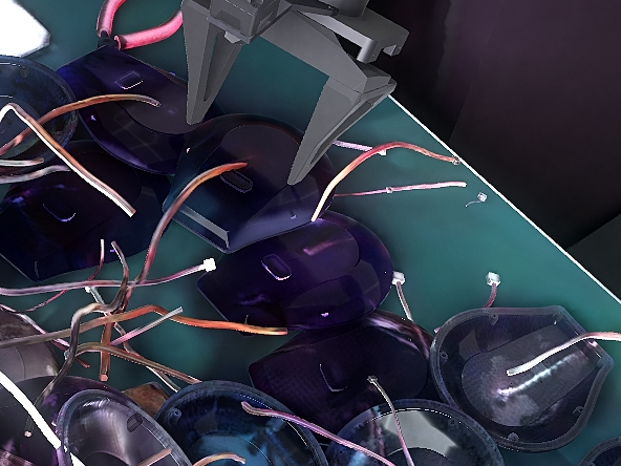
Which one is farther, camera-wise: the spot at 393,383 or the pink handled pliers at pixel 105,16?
the pink handled pliers at pixel 105,16

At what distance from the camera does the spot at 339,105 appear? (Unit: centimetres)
approximately 63.0 centimeters

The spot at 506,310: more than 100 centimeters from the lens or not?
no

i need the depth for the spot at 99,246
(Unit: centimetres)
approximately 69.1 centimeters

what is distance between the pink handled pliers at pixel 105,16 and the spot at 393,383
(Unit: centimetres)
approximately 33.6 centimeters

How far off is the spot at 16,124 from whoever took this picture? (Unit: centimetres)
approximately 74.3 centimeters

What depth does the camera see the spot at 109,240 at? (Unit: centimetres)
approximately 69.4 centimeters

